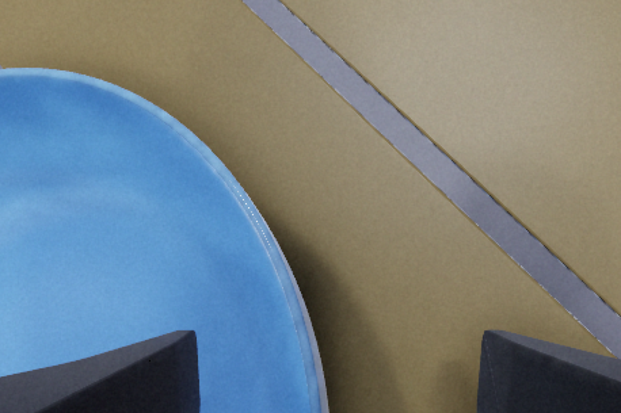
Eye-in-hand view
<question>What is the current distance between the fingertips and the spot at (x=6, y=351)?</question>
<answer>89 mm</answer>
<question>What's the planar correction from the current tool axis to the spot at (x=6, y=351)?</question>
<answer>left by 69 mm / down by 24 mm</answer>
